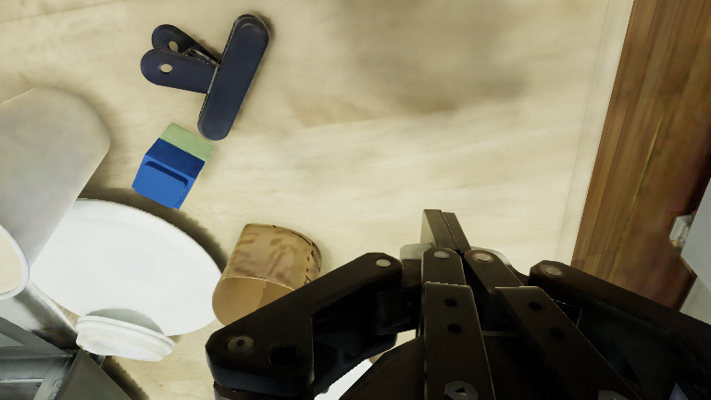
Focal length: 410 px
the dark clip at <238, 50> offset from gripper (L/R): 10.2 cm to the left.
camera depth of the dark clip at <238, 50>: 22.9 cm.
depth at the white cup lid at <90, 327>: 38.2 cm.
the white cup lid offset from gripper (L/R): 28.8 cm to the left.
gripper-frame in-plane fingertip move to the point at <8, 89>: 26.5 cm to the left / 4.5 cm up.
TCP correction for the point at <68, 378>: 32.6 cm to the left / 23.9 cm down.
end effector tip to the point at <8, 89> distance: 29.1 cm.
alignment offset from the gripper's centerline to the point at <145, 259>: 22.3 cm to the left / 10.3 cm down.
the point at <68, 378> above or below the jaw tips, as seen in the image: Below.
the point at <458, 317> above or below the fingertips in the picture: Below.
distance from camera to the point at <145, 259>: 35.7 cm.
